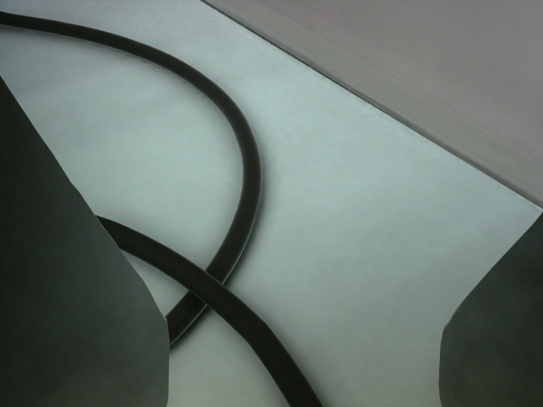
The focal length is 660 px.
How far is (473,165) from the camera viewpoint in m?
0.234

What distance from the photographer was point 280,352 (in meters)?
0.142

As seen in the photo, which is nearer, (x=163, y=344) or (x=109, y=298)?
(x=109, y=298)

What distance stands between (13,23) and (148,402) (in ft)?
0.857

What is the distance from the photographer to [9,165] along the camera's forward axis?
0.140ft

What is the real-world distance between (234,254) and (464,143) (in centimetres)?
11.3

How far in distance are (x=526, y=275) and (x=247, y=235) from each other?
0.406 ft

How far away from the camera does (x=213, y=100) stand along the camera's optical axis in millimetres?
238

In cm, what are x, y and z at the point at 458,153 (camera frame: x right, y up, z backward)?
(6.8, 1.8, -23.9)

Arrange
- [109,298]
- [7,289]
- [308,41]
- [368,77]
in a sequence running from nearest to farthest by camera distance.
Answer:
[7,289], [109,298], [368,77], [308,41]

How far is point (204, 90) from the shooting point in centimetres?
24.3

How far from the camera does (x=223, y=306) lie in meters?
0.153

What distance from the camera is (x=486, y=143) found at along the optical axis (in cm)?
24.3

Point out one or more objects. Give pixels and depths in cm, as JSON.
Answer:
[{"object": "long black cable", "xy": [207, 292], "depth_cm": 15.6}]

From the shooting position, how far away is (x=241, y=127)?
0.718 ft

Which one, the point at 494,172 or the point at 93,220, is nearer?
the point at 93,220

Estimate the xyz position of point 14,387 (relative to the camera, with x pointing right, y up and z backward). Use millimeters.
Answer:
(-17, -12, -44)
